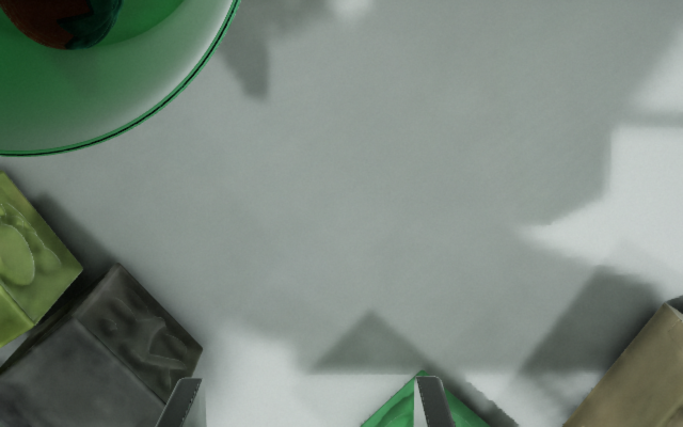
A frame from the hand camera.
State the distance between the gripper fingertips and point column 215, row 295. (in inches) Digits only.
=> 5.1
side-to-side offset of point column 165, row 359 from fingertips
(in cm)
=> 6.2 left
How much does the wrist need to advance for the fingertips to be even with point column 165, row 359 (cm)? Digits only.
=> 9.1
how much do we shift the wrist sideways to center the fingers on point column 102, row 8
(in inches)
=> 2.8 left
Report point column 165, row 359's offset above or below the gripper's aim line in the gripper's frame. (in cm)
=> 2.6 down
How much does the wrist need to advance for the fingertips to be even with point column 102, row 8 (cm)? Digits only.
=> 7.1
